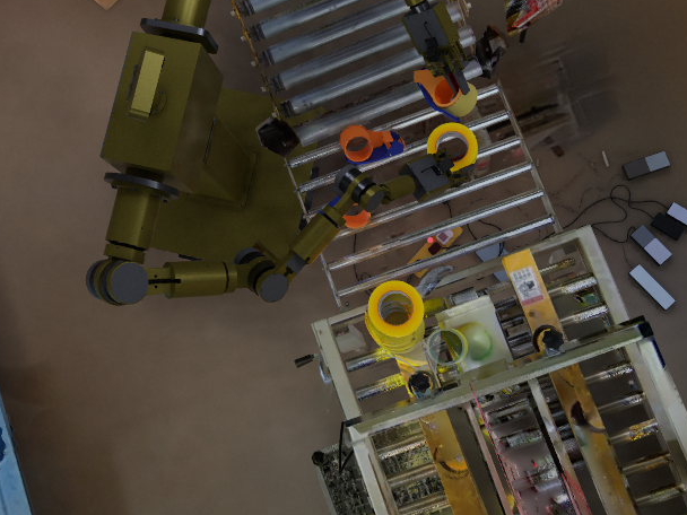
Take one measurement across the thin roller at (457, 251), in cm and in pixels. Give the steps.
True size ≈ 55.2 cm
Edge pixels: (337, 294), (553, 218)
Size in the image = √((553 - 337)² + (294 - 218)²) = 229 px
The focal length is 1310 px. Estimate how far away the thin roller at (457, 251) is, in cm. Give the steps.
Depth = focal length × true size / size in the image = 1310 × 55.2 / 229 = 315.8 cm
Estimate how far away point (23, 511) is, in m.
3.788
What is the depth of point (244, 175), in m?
3.713
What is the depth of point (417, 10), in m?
2.843
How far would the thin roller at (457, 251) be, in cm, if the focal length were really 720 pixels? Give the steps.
Depth = focal length × true size / size in the image = 720 × 55.2 / 229 = 173.6 cm
